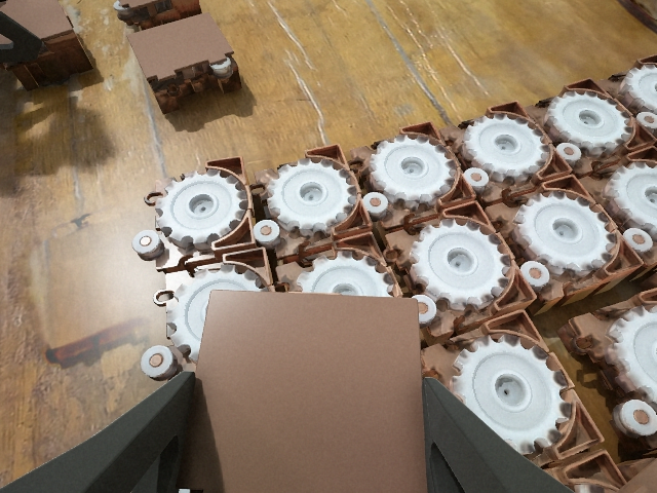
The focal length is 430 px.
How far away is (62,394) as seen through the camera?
201 mm

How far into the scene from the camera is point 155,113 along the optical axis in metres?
0.29

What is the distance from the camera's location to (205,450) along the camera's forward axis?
0.330ft

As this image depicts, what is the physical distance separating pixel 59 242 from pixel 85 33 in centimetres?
19.3

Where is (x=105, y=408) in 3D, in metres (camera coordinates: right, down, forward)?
(-0.102, 0.074, 0.198)

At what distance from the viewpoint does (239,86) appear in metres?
0.30

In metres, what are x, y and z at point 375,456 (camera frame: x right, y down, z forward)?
(0.011, 0.048, 0.100)

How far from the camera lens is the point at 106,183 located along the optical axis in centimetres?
26.4

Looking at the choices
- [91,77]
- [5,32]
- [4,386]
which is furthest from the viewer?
[91,77]

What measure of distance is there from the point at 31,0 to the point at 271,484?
0.36m

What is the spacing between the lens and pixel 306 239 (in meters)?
0.22

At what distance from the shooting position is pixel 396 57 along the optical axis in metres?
0.32

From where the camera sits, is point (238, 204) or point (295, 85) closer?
point (238, 204)

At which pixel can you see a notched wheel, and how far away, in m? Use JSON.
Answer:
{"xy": [204, 207], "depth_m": 0.225}

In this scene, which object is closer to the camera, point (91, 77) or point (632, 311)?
point (632, 311)

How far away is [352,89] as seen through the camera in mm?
306

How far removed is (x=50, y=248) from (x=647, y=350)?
29.7 cm

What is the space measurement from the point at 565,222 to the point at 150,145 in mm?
247
